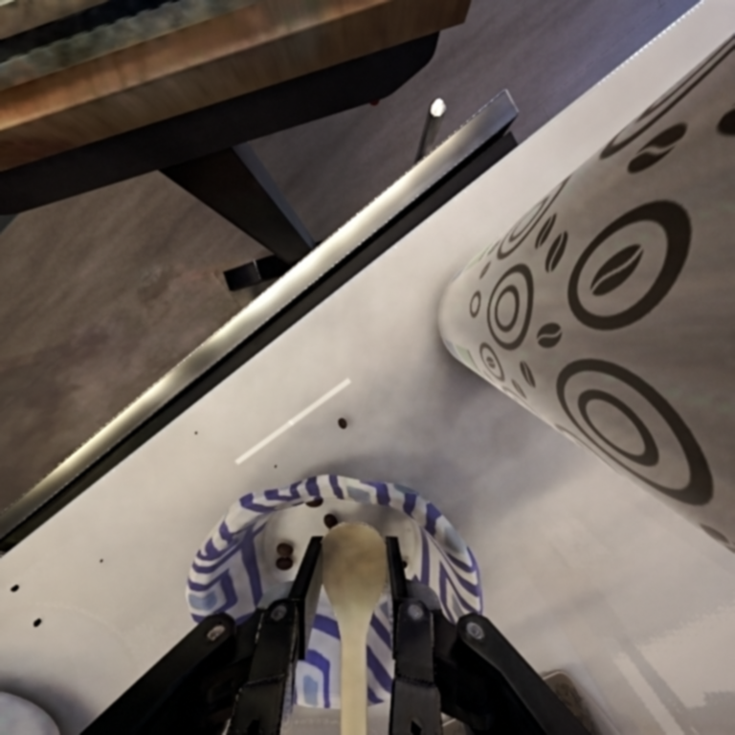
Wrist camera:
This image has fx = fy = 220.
please estimate depth for the cream utensil at [360, 567]
(in millimetres) Tell me briefly. Answer: Approximately 119 millimeters.
Based on this photo, what's the distance between the cream utensil at [360, 567] and the spot at [366, 733], in millimetres? Tell me briefly. Answer: Around 75 millimeters.
The spot at [89, 89] vs the spot at [267, 199]: is the first one farther from the camera? Return a boolean. Answer: False
Quick one: depth of the spot at [378, 301], in millimetres? Answer in a sentence. Answer: It's about 118 millimeters away.
the depth at the spot at [659, 35], in millimetres? Tell me briefly. Answer: 96 millimeters from the camera.
